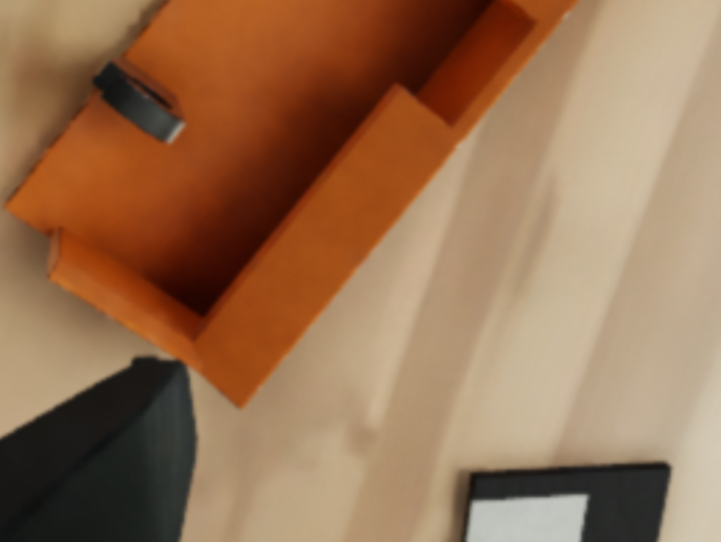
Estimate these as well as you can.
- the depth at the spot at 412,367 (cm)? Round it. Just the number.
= 25
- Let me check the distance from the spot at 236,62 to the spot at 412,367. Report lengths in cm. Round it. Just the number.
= 8
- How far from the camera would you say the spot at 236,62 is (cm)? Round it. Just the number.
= 21
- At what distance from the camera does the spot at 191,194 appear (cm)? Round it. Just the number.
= 22
